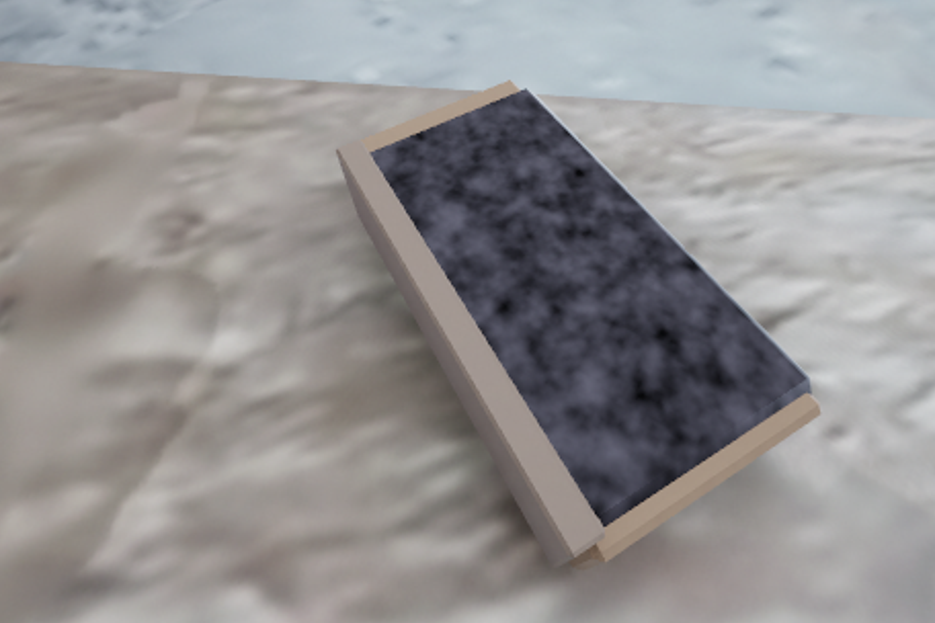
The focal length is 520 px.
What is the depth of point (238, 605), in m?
0.074
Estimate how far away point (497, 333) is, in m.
0.071
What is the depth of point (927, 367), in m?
0.088
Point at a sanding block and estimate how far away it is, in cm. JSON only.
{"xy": [577, 402], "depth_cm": 6.5}
